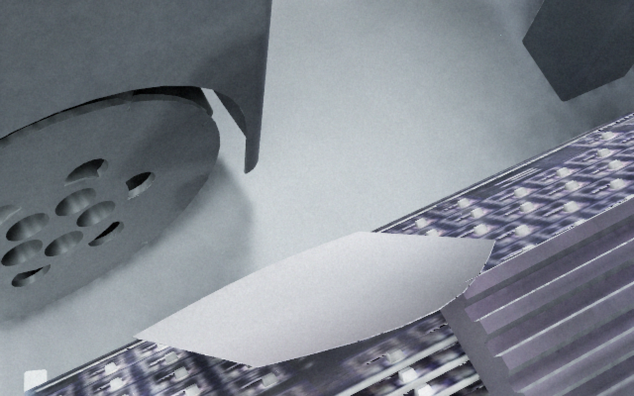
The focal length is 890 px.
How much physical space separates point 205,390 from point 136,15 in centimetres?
13.4

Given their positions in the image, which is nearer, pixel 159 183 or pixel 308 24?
pixel 159 183

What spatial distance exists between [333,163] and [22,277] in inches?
7.77

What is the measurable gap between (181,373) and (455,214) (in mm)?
121

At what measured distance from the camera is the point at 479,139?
1.892ft

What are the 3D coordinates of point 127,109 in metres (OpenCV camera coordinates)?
(-0.078, -0.036, 0.366)

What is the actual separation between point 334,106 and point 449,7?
0.116 meters

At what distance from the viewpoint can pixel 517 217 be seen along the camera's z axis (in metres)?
0.301

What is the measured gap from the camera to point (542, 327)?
0.211 metres

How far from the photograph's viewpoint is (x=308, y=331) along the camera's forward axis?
213 millimetres

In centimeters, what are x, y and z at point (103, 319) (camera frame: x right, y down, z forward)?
(-12.1, 6.9, 50.5)

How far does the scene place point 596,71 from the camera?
56.8 cm

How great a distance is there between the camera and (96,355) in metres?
0.496

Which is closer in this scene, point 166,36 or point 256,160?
point 166,36

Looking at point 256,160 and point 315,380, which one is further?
point 256,160

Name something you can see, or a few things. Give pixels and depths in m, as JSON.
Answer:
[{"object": "paper slip", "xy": [347, 282], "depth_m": 0.241}]

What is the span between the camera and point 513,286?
0.214 metres

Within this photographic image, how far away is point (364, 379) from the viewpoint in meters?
0.220
